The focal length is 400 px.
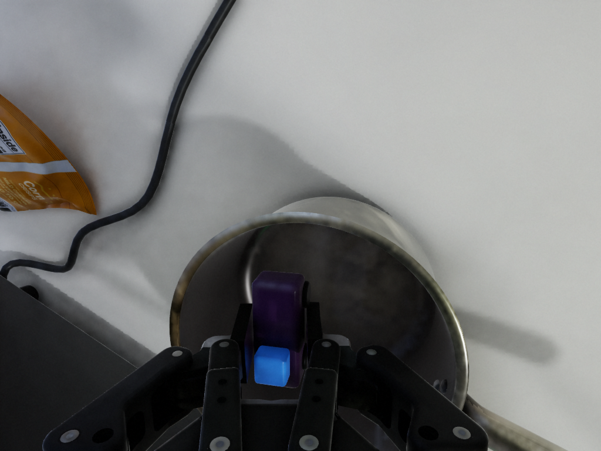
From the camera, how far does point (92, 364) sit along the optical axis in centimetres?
30.0

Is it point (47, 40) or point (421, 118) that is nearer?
point (421, 118)

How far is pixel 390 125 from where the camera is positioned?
0.24 meters

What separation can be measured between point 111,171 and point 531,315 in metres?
0.31

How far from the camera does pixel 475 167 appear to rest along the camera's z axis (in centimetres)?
23.8

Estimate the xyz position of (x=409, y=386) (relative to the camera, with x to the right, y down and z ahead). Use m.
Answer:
(0.039, 0.057, 0.144)

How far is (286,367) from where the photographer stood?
19.4 centimetres

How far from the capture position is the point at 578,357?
0.25m

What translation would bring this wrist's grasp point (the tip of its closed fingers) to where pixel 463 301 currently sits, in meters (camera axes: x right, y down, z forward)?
(0.116, -0.003, 0.043)

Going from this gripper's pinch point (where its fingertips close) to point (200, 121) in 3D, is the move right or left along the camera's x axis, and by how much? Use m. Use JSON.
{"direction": "left", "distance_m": 0.058}

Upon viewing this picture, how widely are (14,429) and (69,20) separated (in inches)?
10.51

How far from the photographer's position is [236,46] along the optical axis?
10.09 inches

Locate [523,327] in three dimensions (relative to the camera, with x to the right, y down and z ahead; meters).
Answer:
(0.140, 0.064, 0.255)

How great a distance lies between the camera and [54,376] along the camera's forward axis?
10.96 inches

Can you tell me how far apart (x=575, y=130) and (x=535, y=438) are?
159mm

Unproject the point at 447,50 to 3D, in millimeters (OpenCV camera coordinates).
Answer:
(82, -97, 226)

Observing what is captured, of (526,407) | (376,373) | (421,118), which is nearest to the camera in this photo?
(376,373)

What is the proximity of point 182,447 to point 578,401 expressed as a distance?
0.26 metres

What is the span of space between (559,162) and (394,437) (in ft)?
0.57

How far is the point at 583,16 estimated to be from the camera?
0.676 feet

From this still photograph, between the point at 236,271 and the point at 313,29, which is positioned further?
the point at 236,271

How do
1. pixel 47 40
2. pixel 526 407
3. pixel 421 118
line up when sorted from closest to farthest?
1. pixel 421 118
2. pixel 526 407
3. pixel 47 40

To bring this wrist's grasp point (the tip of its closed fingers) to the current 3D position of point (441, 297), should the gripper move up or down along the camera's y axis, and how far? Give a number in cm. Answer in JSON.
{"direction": "up", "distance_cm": 2.0}

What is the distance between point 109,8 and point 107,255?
0.18 meters

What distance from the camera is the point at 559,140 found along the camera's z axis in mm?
223

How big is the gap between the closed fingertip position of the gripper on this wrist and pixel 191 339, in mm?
57

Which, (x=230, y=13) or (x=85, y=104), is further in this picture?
(x=85, y=104)
